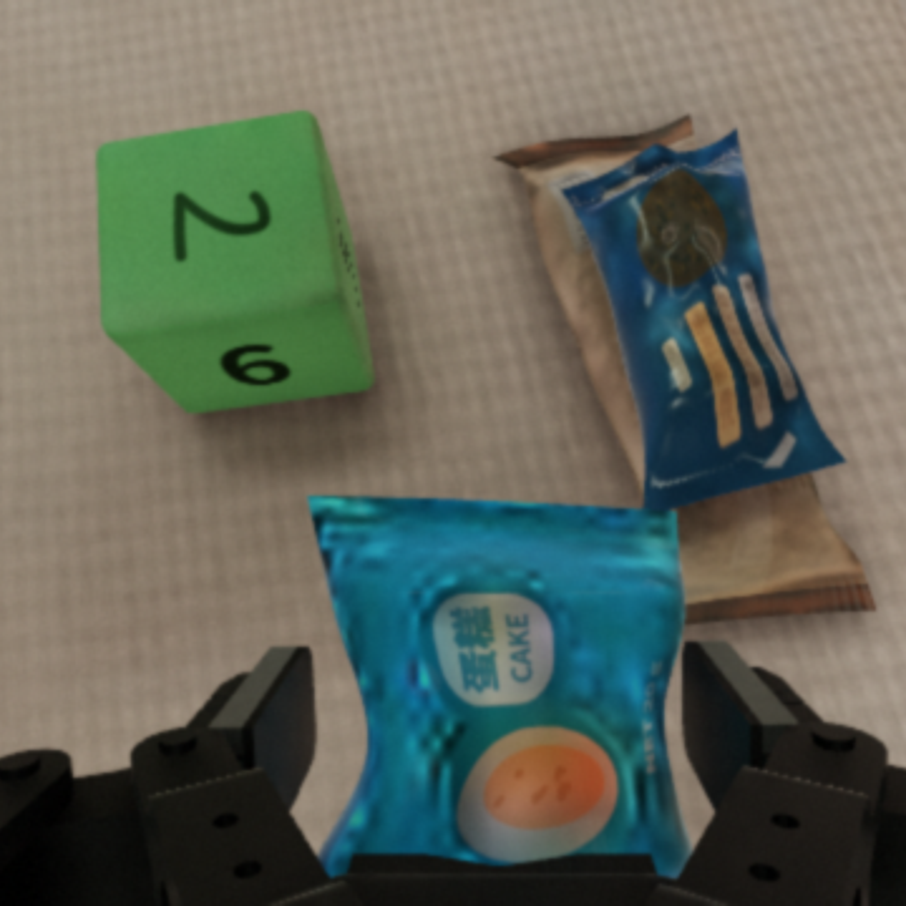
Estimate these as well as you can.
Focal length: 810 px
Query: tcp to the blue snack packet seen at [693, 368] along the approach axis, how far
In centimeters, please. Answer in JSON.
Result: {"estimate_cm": 9.1}
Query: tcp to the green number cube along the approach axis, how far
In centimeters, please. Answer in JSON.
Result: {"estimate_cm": 9.4}
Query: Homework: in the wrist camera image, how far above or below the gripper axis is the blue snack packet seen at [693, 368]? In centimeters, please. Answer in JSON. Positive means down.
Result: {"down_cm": -5.9}
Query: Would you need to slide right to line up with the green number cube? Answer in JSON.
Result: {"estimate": false}
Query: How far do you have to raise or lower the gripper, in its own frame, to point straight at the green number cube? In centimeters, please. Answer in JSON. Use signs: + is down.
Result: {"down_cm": -8.1}
